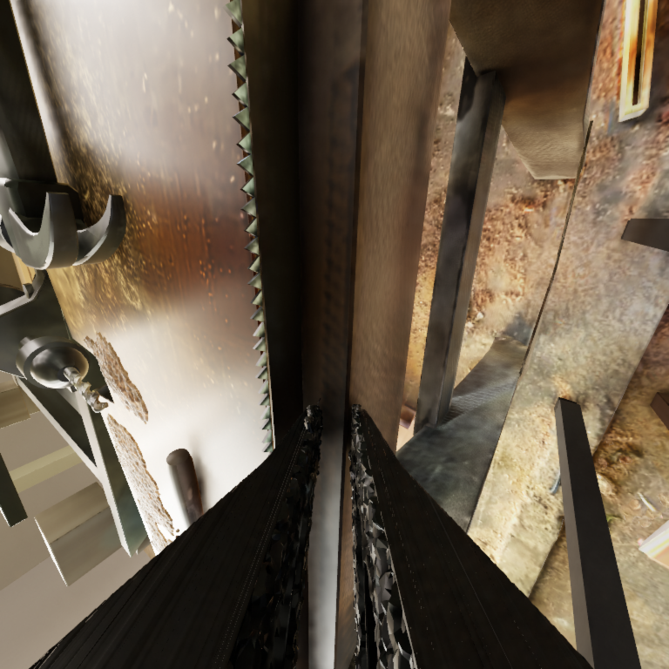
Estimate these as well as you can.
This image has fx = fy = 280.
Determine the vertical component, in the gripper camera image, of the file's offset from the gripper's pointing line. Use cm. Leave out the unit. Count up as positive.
-14.1
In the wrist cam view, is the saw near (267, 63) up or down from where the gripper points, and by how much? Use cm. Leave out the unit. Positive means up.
9.8
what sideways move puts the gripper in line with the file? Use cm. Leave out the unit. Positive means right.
-11.7
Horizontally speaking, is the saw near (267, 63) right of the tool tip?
nope
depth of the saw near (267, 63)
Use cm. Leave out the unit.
6.6
